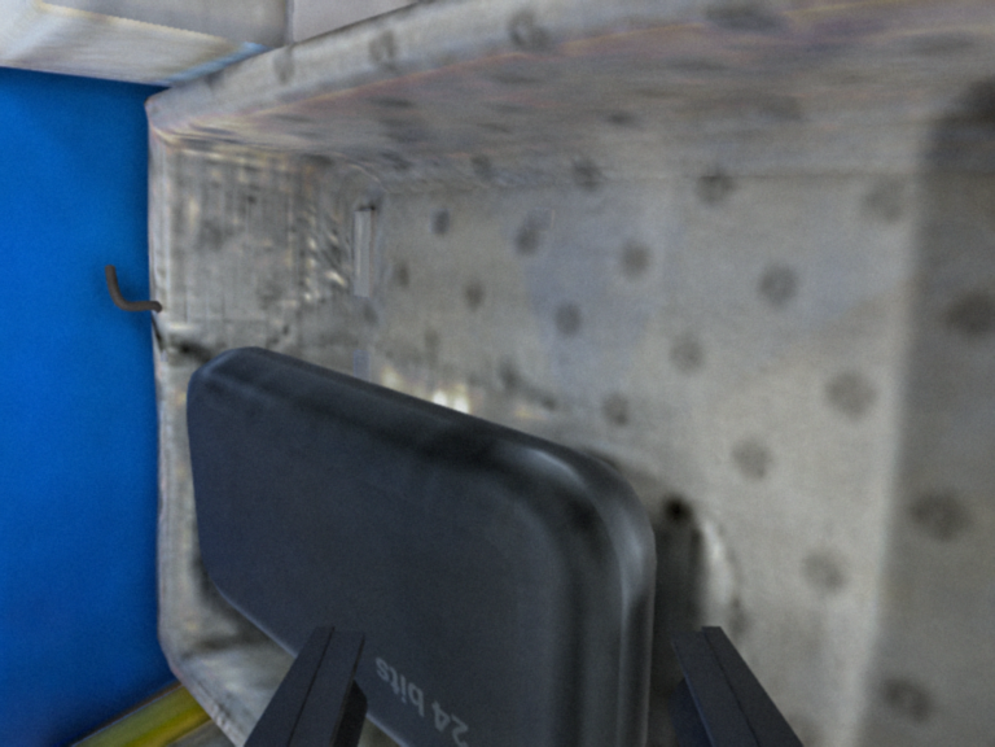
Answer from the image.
- how much left or right till im lined up with the spot at pixel (316, 311)
No need to be exact.
- 3 inches left
- Along the approach vector, what's the offset from the TCP to the spot at pixel (303, 348)? No need to be exact.
- ~7 inches
- How should I move — left/right, up/down — so the gripper aims at the spot at pixel (303, 348)? No need to be exact.
- 4 inches left, 2 inches up
- from the fingertips, is the spot at pixel (432, 59) under 3 inches away
- no
- What is the forward (approach-axis) distance from the jaw tips to the spot at pixel (316, 311)? No need to be exact.
- ~7 inches
